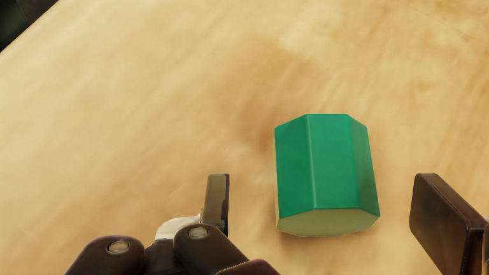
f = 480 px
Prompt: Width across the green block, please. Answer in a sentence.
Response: In reality, the green block is 3.8 centimeters wide.

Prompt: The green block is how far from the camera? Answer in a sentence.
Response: Along the camera's viewing axis, the green block is 17.5 centimeters out.

